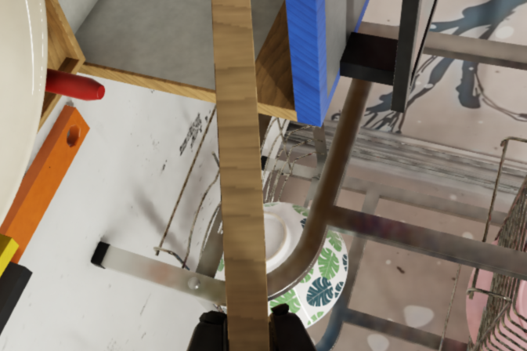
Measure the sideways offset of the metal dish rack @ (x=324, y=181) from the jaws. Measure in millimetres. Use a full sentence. In the left-right direction, the metal dish rack @ (x=324, y=181) is displaced from the claw by 72 millimetres to the right.
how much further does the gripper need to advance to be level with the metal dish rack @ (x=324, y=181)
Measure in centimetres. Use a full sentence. The approach-axis offset between the TCP and the metal dish rack @ (x=324, y=181) is 28.2 centimetres.
